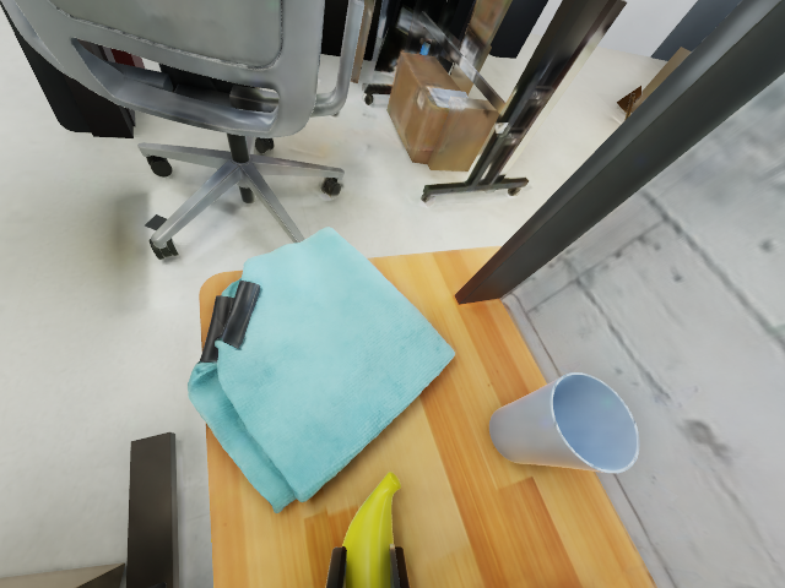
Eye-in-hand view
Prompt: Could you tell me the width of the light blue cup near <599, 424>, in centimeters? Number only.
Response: 5.0

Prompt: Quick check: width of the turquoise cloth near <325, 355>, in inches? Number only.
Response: 6.1

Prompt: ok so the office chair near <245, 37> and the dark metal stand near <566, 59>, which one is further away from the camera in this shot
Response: dark metal stand

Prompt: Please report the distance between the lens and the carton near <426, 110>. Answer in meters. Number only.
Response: 1.141

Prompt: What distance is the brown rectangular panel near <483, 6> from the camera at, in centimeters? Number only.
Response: 128.0

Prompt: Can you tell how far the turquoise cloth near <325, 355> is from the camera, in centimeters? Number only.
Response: 18.8

